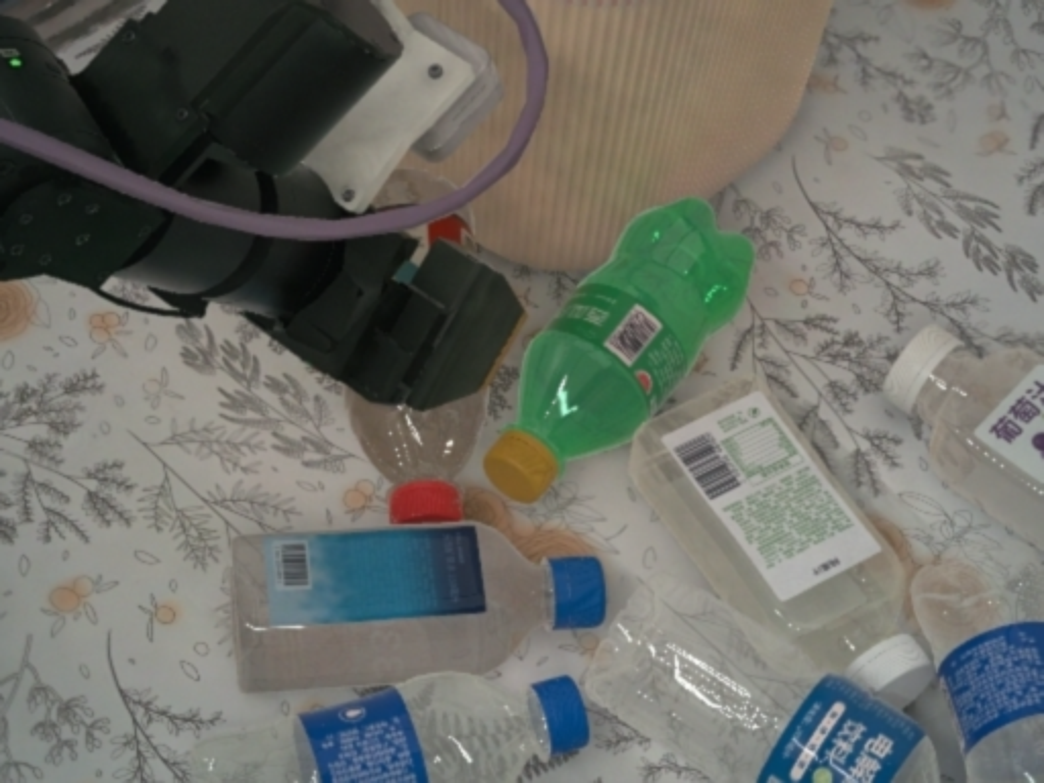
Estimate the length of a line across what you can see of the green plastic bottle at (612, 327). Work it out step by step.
True span: about 6.1 cm
Opposite edges: (572, 293), (679, 383)
Span in the image = sqrt((679 - 572)^2 + (383 - 293)^2) = 140 px
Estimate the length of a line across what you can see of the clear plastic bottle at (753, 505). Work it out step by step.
True span: about 14.1 cm
Opposite edges: (677, 406), (872, 659)
Span in the image = sqrt((872 - 677)^2 + (659 - 406)^2) = 319 px
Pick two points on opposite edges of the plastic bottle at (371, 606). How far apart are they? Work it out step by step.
True span: about 13.9 cm
Opposite edges: (230, 615), (568, 594)
Span in the image = sqrt((568 - 230)^2 + (615 - 594)^2) = 339 px
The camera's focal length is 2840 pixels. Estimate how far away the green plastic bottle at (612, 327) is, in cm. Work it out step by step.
Depth = focal length * true span / span in the image = 2840 * 6.1 / 140 = 123.7 cm
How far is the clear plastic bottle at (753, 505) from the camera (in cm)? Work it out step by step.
Depth = focal length * true span / span in the image = 2840 * 14.1 / 319 = 125.5 cm
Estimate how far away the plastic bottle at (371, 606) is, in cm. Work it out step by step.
Depth = focal length * true span / span in the image = 2840 * 13.9 / 339 = 116.4 cm
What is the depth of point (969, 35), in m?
1.406
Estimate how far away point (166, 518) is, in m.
1.219
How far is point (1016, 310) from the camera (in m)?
1.311
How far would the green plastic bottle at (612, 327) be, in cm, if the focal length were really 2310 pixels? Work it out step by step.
Depth = focal length * true span / span in the image = 2310 * 6.1 / 140 = 100.7 cm
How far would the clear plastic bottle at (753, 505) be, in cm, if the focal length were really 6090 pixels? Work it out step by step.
Depth = focal length * true span / span in the image = 6090 * 14.1 / 319 = 269.2 cm
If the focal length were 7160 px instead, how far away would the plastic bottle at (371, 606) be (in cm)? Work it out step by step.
Depth = focal length * true span / span in the image = 7160 * 13.9 / 339 = 293.6 cm
